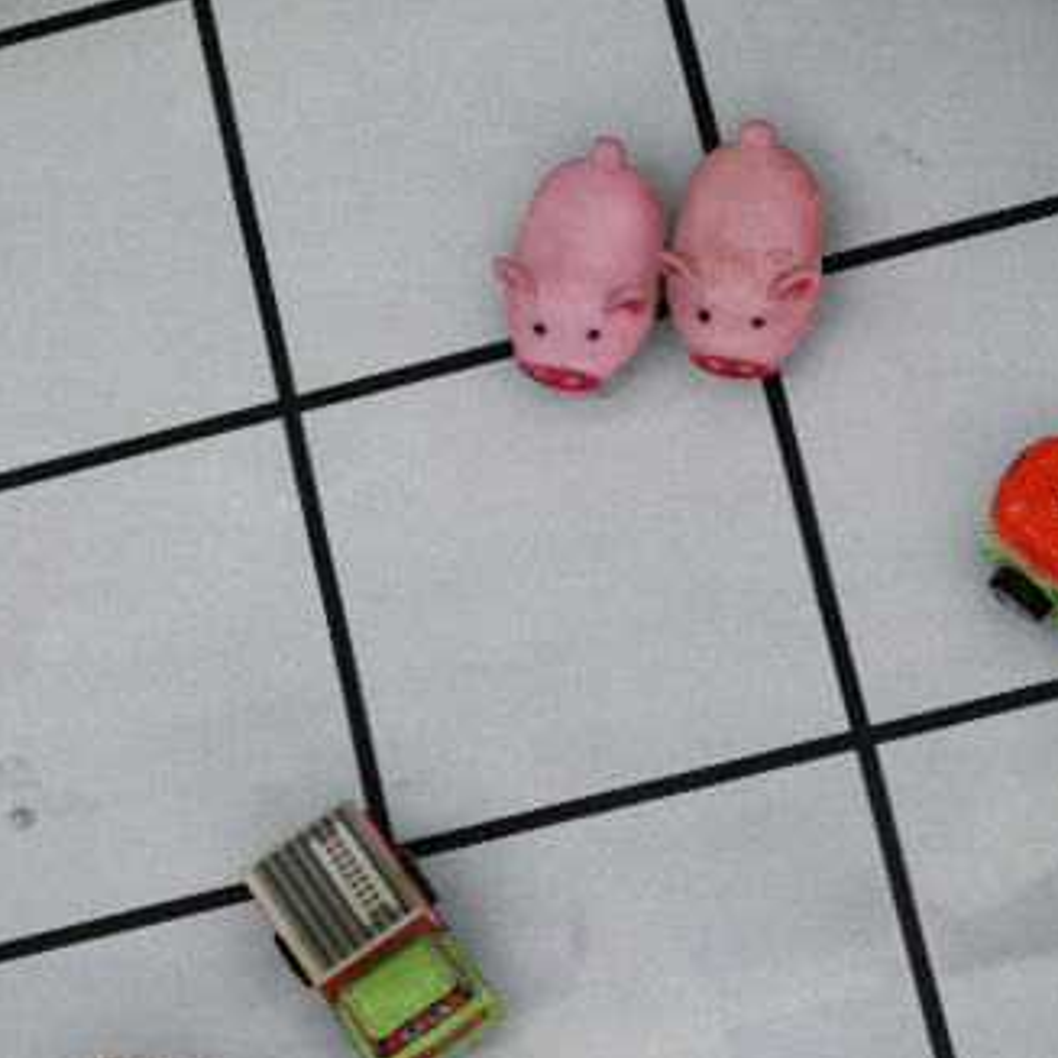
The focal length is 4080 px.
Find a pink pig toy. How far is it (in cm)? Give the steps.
Pixel: (752, 305)
Opposite edges: (735, 378), (745, 123)
Apparent span = √((745 - 735)² + (378 - 123)²) = 255 px
Physical span ≈ 5.2 cm
Distance from the camera = focal length × physical span / apparent span = 4080 × 5.2 / 255 = 83.2 cm
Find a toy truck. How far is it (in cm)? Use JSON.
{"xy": [1053, 490], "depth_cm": 79.4}
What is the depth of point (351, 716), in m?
0.844
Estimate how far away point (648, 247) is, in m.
0.838
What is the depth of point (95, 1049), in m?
0.835
